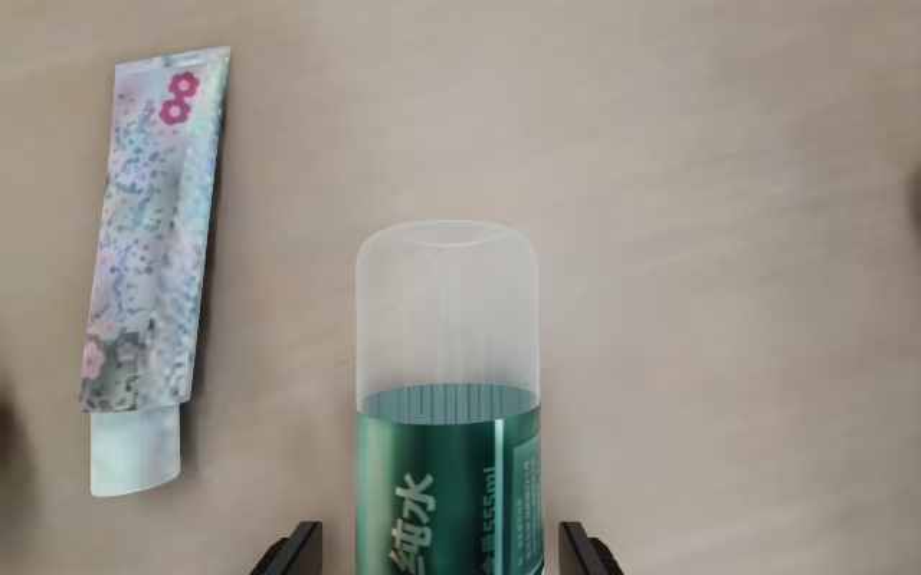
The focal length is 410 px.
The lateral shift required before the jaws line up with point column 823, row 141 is 17.2 cm to the right.
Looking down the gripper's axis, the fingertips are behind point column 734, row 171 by 2.9 cm.
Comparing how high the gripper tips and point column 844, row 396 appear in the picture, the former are lower.
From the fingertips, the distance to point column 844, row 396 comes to 18.3 cm.
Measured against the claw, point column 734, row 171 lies right.
